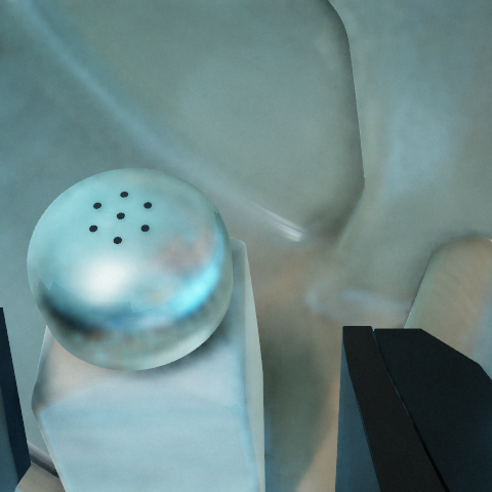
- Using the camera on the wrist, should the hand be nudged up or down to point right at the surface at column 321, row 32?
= up
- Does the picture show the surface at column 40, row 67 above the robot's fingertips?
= yes
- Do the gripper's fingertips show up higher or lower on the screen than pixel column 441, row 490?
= higher
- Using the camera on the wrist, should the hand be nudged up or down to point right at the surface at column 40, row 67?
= up
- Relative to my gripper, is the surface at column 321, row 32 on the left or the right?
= right
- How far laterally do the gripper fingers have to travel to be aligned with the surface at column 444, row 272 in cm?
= right by 4.9
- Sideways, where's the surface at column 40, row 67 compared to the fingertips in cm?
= left by 4.5
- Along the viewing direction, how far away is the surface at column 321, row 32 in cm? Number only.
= 13.7
